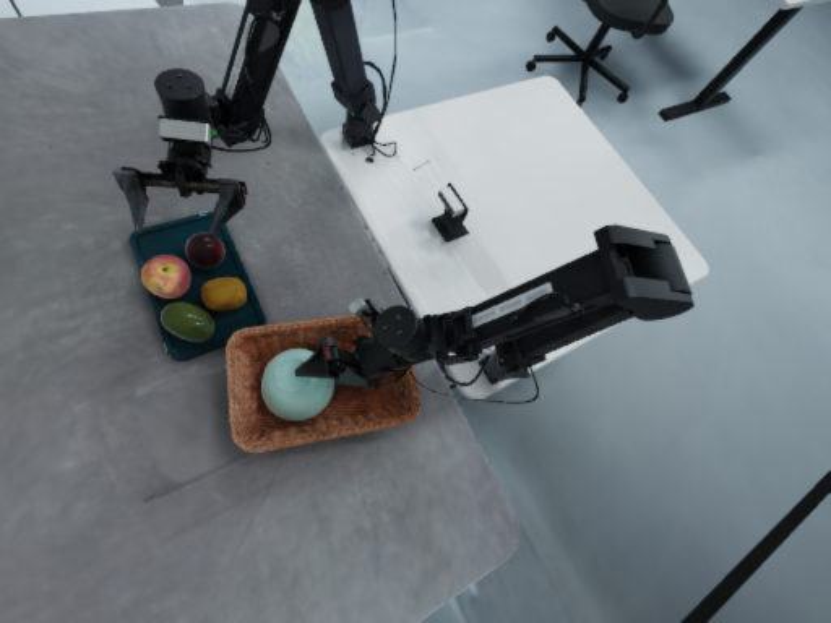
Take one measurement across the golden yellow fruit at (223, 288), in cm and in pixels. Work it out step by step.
Actual size ≈ 5.5 cm
Edge pixels: (223, 277), (223, 309)
Apparent size = 309 - 277 = 32 px
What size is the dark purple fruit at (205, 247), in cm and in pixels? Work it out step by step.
Actual size ≈ 6.1 cm
Edge pixels: (205, 232), (205, 267)
Apparent size = 267 - 232 = 35 px
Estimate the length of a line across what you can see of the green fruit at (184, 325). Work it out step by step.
Actual size ≈ 5.8 cm
Edge pixels: (179, 337), (195, 305)
Apparent size = √((195 - 179)² + (337 - 305)²) = 36 px
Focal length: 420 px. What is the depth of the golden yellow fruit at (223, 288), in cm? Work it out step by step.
Depth = focal length · actual size / apparent size = 420 · 5.5 / 32 = 72.2 cm
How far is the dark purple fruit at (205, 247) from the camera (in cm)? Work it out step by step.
Depth = focal length · actual size / apparent size = 420 · 6.1 / 35 = 73.2 cm
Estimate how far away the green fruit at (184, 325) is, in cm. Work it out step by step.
Depth = focal length · actual size / apparent size = 420 · 5.8 / 36 = 67.7 cm
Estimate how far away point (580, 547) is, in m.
1.46
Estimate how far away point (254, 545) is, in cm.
62.7
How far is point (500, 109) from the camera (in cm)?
111.2
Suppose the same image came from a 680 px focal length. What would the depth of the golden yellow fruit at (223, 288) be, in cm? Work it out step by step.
Depth = focal length · actual size / apparent size = 680 · 5.5 / 32 = 116.9 cm
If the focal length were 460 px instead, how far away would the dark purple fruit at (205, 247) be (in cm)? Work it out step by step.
Depth = focal length · actual size / apparent size = 460 · 6.1 / 35 = 80.2 cm
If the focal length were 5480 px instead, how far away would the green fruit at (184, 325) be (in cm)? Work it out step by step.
Depth = focal length · actual size / apparent size = 5480 · 5.8 / 36 = 882.9 cm
